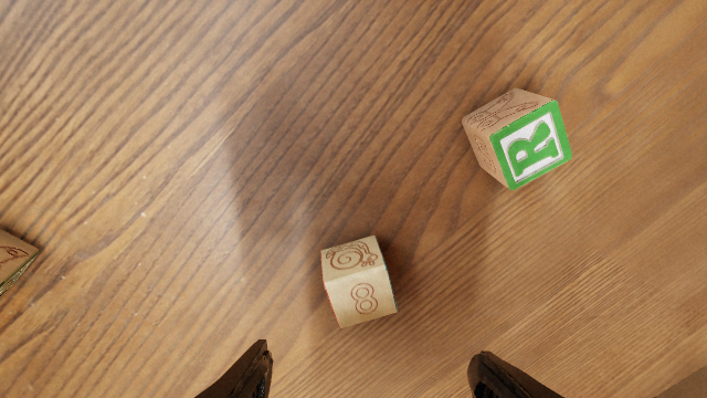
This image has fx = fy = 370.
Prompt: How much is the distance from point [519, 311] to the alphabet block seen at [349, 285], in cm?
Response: 13.0 centimeters

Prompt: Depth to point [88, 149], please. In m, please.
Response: 0.160 meters

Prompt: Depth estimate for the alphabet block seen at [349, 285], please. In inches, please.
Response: 6.8 inches

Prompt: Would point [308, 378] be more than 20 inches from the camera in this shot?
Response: nope

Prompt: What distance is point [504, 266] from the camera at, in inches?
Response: 8.7 inches

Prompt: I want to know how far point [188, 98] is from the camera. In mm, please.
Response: 157 millimeters

